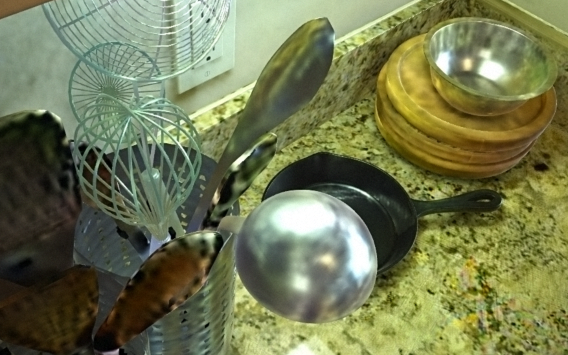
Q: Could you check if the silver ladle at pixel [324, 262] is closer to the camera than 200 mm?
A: no
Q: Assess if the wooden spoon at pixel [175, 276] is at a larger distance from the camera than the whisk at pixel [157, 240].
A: no
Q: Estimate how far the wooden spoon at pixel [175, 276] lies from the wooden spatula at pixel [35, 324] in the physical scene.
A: 78 mm
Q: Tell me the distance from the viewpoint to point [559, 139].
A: 773 mm
